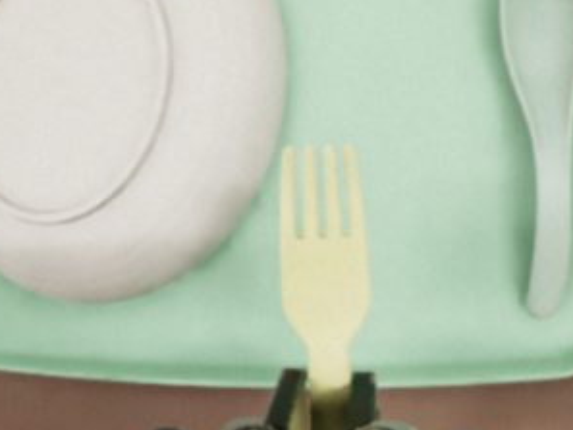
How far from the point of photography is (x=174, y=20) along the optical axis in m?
0.198

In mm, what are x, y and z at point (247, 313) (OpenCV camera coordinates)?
(-17, 42, 229)

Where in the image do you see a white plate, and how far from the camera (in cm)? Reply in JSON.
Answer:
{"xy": [47, 164], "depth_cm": 21.4}

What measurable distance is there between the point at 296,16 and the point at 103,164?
99mm

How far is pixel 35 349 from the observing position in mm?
253

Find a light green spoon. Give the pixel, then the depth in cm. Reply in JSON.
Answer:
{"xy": [541, 29], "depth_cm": 19.2}

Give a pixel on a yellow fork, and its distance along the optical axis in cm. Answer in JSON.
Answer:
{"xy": [336, 305], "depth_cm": 15.1}

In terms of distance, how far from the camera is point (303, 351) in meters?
0.225

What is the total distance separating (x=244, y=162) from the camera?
0.685 ft

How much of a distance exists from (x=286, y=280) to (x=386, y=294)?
0.253 ft

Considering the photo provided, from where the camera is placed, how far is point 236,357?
0.759 feet

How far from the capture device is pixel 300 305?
0.152 m

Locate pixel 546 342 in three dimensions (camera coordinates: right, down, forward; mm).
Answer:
(110, 55, 205)

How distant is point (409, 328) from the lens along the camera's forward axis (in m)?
0.216

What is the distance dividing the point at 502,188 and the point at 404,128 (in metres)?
0.047

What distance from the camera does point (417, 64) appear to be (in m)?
0.207

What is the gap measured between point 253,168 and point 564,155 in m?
0.121
